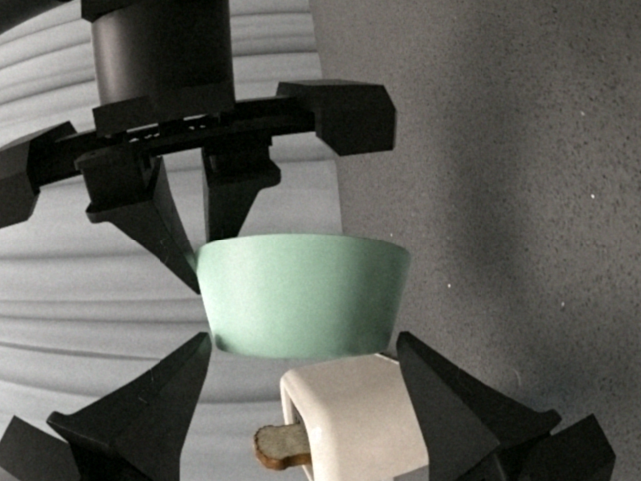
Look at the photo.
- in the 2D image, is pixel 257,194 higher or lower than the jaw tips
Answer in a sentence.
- In the 2D image, pixel 257,194 appears higher than the jaw tips.
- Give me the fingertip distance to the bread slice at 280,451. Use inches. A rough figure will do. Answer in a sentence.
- Measured at the fingertips, my distance to the bread slice at 280,451 is 11 inches.
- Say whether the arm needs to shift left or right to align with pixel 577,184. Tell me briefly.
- To grasp pixel 577,184, the jaws have to slide right.
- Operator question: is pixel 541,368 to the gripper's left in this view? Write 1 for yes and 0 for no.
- 0
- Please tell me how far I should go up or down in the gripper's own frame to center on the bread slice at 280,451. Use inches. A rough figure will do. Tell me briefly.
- It's 11 inches down.
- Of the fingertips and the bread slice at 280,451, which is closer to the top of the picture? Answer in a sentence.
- The fingertips are closer to the top edge than the bread slice at 280,451.
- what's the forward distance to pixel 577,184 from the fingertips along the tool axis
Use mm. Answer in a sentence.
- The forward distance from the fingertips along the approach axis to pixel 577,184 is 50 millimetres.
